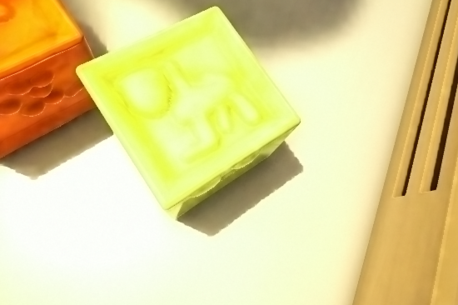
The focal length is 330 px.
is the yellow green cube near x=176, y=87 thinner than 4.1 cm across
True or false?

False.

